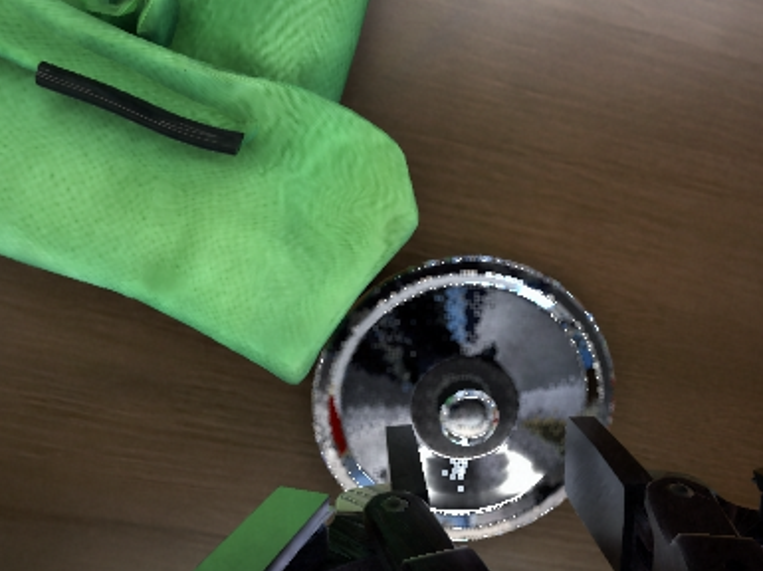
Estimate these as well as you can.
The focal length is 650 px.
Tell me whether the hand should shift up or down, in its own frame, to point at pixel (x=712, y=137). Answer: up
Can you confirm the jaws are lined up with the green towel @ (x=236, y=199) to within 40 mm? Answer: no
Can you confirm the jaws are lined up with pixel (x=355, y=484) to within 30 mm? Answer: no
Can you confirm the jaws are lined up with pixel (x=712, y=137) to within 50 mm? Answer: no
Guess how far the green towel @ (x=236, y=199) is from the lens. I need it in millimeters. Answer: 171
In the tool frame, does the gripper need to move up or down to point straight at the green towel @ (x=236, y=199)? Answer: up
